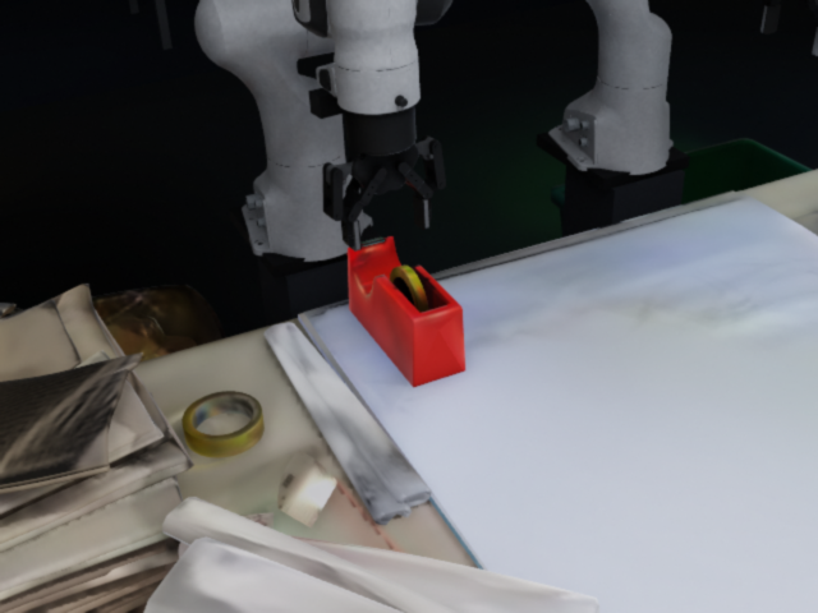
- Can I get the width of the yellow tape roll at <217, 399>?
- About 0.09 m
